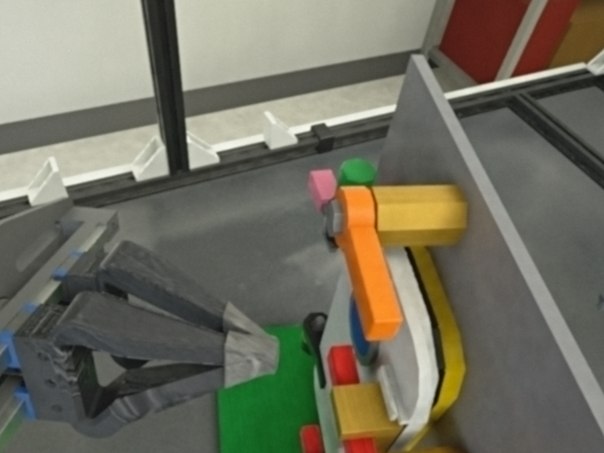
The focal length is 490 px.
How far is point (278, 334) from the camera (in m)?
0.376
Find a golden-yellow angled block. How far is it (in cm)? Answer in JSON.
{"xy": [355, 406], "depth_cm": 17.0}
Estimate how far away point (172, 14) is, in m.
0.345
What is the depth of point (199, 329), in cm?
17.9
